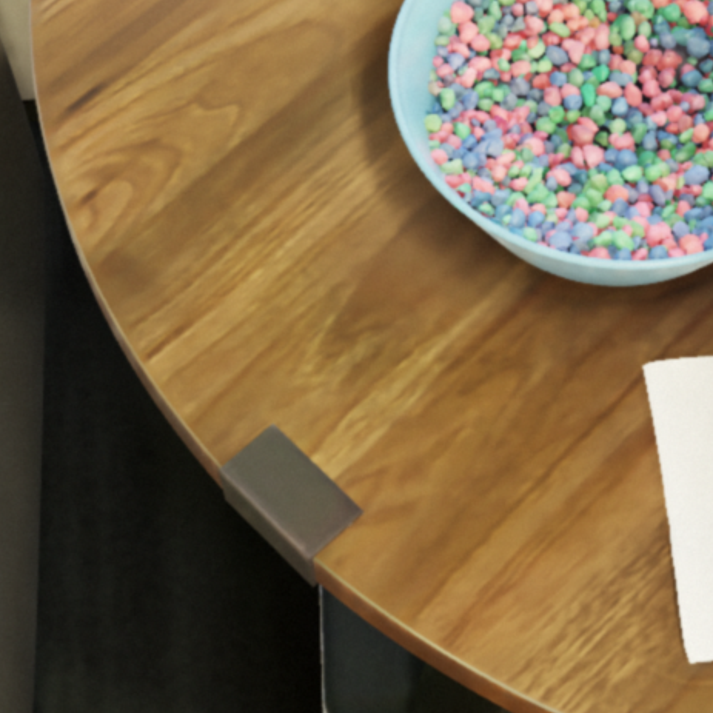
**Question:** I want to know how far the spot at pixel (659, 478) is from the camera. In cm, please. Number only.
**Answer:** 82.3

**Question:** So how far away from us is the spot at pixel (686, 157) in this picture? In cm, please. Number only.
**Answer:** 84.3

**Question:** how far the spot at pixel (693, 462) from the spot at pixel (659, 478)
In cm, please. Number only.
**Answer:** 1.4

